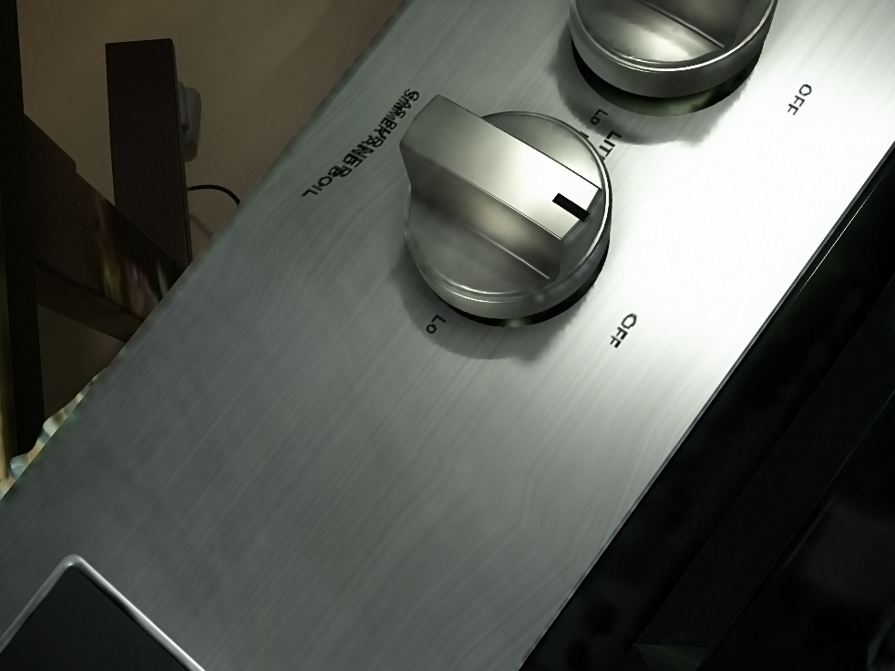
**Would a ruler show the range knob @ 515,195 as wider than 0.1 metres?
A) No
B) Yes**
A)

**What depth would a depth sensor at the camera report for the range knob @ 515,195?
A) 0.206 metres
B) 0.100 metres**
A)

